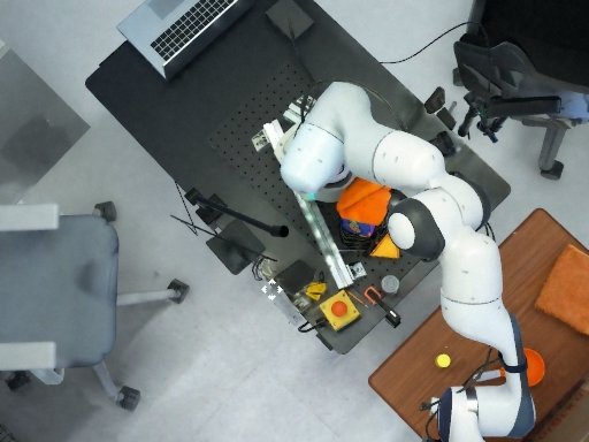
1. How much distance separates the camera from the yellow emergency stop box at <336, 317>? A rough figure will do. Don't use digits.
Seven feet.
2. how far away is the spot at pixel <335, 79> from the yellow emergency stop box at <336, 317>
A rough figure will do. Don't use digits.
Two feet.
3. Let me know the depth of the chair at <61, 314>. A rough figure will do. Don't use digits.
Eight feet.
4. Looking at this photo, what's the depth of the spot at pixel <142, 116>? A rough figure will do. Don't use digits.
Seven feet.
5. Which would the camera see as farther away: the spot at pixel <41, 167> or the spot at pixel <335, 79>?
The spot at pixel <41, 167>.
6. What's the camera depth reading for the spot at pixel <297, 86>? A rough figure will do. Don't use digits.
Seven feet.
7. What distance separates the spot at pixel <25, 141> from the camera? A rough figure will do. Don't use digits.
Nine feet.
